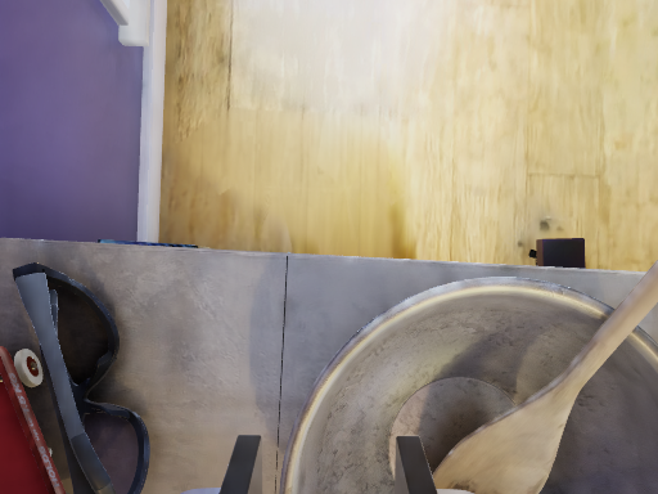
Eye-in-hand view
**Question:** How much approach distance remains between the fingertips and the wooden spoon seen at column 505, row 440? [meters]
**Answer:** Estimated 0.116 meters.

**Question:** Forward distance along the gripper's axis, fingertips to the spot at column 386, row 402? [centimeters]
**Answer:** 15.1 centimeters in the pointing direction.

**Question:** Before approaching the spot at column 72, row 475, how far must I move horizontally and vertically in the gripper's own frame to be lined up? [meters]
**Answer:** It's 0.118 meters to the left and 0.051 meters down.

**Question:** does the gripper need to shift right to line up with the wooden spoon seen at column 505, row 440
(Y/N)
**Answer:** Y

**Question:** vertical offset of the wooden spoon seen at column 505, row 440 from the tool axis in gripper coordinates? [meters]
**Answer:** Go 0.047 meters down.

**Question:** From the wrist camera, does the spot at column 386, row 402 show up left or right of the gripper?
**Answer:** That's right.

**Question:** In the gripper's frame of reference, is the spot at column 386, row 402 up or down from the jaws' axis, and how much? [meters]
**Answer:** The gripper's vertical error to the spot at column 386, row 402, expressed in its own frame, is 0.041 meters down.

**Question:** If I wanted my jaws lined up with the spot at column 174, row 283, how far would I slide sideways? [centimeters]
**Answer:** Should be 8.6 centimeters to the left.

